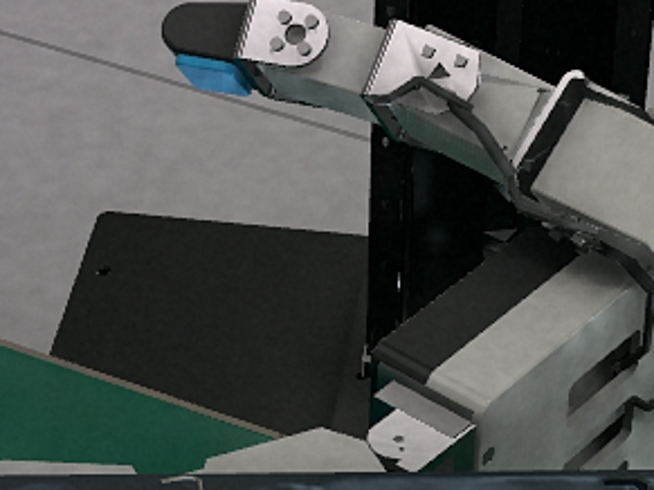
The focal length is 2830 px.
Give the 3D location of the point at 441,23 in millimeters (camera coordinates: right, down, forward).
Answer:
(59, -114, 1458)

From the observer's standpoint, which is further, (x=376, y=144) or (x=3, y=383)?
(x=376, y=144)

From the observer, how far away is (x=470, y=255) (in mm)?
1545

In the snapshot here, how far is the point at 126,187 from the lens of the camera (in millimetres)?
2382

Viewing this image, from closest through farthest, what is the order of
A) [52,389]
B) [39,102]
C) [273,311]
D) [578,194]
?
[578,194] < [52,389] < [273,311] < [39,102]

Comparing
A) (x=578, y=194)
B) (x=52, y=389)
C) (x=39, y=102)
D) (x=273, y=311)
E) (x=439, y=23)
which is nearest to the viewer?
(x=578, y=194)

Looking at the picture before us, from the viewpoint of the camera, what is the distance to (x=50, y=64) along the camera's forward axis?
8.302 feet

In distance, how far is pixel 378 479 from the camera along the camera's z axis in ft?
2.255

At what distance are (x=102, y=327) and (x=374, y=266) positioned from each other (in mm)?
216

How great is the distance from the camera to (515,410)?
744mm

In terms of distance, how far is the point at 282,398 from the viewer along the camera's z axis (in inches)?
63.24

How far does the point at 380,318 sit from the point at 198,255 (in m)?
0.211

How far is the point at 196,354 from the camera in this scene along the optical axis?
5.372ft

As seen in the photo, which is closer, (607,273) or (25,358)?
(607,273)

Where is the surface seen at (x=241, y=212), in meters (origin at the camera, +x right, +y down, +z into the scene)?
(-0.071, -0.027, 2.355)

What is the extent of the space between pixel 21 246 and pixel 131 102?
0.737ft

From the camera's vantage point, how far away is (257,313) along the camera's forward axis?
5.473 feet

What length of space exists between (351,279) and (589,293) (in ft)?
3.052

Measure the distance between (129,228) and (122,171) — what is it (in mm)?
670

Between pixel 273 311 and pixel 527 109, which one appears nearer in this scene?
pixel 527 109

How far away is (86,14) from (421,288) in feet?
3.589

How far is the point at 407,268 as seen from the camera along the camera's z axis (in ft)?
5.082

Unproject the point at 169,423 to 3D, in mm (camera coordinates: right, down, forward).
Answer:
(-55, 62, 980)
